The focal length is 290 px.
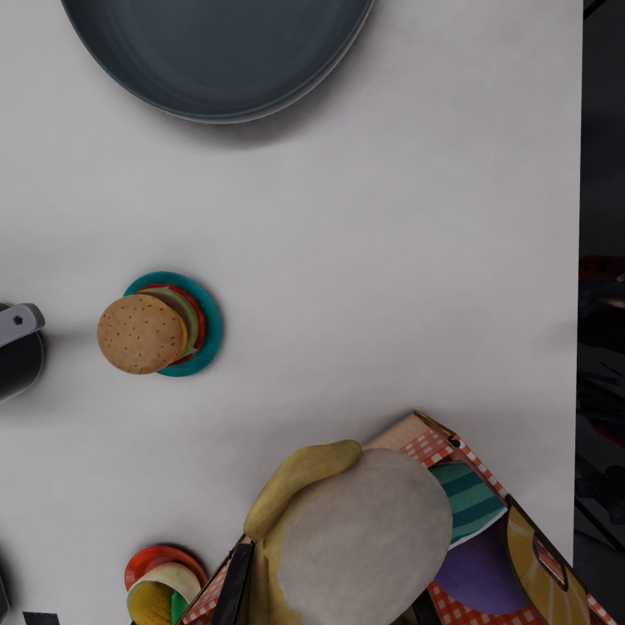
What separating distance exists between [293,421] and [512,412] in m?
0.21

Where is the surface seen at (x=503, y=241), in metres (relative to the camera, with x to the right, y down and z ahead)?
(0.162, -0.060, 0.248)

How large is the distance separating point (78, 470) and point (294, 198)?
384mm

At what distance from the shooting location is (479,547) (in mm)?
189

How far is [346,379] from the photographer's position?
28.3 cm

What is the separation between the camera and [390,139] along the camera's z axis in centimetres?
24.4

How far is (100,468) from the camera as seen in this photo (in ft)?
1.08

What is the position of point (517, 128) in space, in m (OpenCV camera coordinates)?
(0.163, -0.147, 0.233)

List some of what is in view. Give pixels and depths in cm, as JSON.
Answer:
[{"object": "toy burger", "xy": [135, 330], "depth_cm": 22.3}, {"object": "banana plush toy", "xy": [341, 533], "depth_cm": 8.2}]

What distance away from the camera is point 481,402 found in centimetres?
27.3

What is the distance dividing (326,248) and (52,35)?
1.003ft

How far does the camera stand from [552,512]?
28.4 centimetres

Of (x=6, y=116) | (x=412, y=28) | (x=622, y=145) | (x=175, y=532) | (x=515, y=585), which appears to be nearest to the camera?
(x=515, y=585)

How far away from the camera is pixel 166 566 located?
1.043 ft

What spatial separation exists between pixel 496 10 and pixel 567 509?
0.44m

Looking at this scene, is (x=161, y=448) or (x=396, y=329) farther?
(x=161, y=448)

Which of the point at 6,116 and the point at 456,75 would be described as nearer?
the point at 456,75

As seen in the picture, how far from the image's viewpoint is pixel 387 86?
0.24 metres
